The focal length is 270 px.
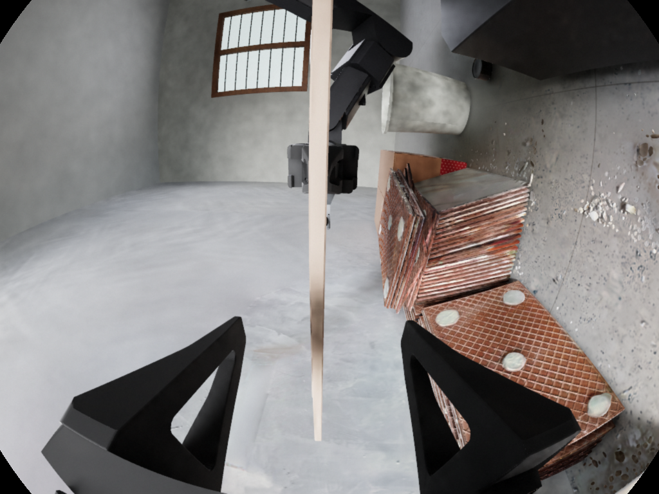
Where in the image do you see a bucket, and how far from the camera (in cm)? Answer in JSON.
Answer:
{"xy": [409, 109], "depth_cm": 82.1}

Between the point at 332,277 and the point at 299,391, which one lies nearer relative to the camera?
the point at 299,391

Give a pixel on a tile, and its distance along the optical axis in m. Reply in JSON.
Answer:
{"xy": [395, 211], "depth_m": 0.667}

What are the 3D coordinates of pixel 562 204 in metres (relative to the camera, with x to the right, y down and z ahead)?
(0.451, -0.083, 0.374)

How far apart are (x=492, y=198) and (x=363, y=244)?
2.327 ft

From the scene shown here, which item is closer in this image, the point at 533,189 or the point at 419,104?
the point at 533,189

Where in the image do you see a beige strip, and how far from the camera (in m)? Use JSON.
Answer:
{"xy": [317, 33], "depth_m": 0.072}

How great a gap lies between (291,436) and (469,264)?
0.514m

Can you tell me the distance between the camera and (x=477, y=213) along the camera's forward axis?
52.0 cm

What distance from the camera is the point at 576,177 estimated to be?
0.328m

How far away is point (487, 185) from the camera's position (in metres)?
0.574

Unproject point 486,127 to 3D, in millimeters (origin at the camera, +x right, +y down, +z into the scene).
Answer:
(498, -381, 688)

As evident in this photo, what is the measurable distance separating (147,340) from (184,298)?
0.200 m

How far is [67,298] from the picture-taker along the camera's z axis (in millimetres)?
574

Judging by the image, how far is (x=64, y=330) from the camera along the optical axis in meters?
0.447

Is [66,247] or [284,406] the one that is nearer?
[284,406]

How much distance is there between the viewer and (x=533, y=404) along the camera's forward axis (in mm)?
40

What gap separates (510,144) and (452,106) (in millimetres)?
338

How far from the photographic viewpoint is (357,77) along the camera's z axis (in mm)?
419

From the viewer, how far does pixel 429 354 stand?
78mm
